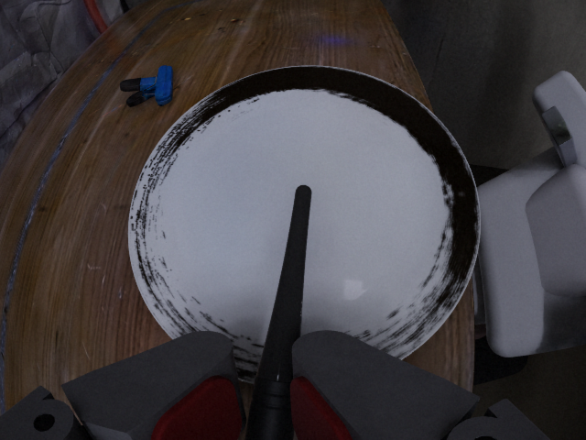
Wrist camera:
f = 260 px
[INFO] depth offset point 84,78 relative to point 417,156 (centimetres): 16.9
[INFO] the blue clip at 164,87 range from camera (centimetres): 25.5
[INFO] point 427,245 z-depth (centimetres): 15.7
[INFO] depth to point 267,321 (centimetres): 15.0
[INFO] point 229,112 depth (from camera) (centimetres): 22.4
[INFO] point 278,434 depth (from camera) (centimetres): 6.7
